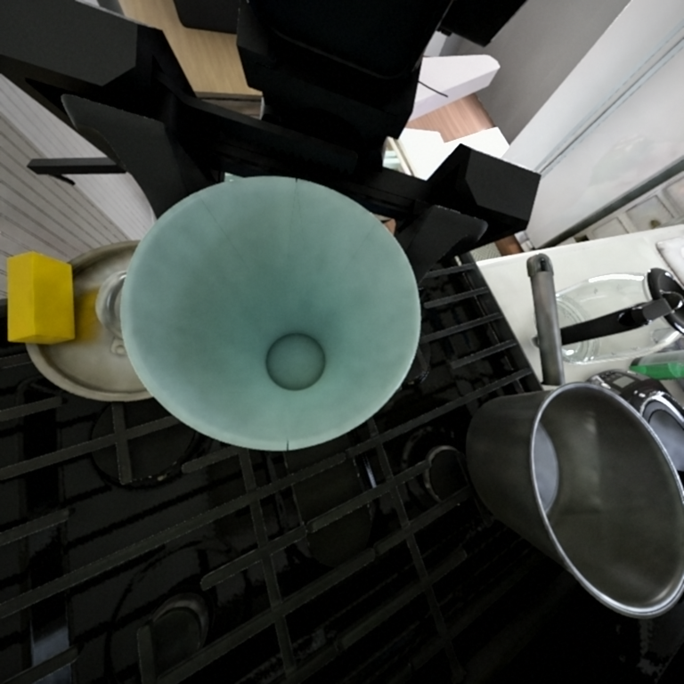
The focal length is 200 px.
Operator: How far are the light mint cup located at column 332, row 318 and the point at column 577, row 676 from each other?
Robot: They're about 44.6 cm apart.
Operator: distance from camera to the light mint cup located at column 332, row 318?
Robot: Maybe 14.3 cm.
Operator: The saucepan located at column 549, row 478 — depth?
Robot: 28.3 cm from the camera.
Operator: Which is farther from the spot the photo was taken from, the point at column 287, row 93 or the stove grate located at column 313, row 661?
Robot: I'd go with the stove grate located at column 313, row 661.
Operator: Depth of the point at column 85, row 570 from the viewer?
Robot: Depth: 17.4 cm.
